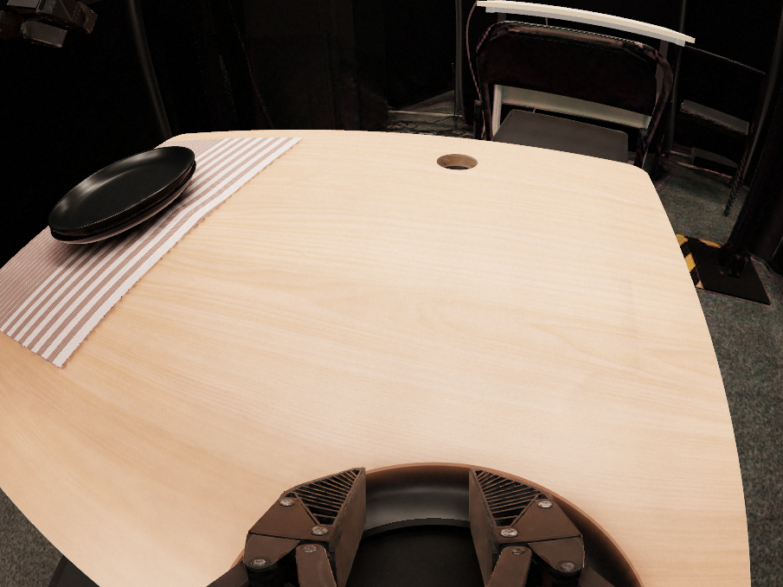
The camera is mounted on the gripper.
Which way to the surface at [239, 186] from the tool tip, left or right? The surface at [239, 186] is positioned to the gripper's left.
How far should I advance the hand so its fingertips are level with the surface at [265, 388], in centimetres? The axial distance from the jaws to the surface at [265, 388] is 7 cm.
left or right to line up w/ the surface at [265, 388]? To bring the tool in line with the surface at [265, 388], nudge it left.
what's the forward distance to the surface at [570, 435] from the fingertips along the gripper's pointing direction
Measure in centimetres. Along where the gripper points, the separation between its tips and the surface at [570, 435] is 5 cm.
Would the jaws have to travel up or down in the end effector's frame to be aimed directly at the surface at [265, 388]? For pointing at the surface at [265, 388], the required vertical shift in gripper coordinates is up.
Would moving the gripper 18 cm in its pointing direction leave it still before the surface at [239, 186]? yes
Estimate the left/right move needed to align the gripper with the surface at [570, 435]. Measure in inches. Compared with the fingertips, the surface at [570, 435] sits off to the side by 3 in to the right.
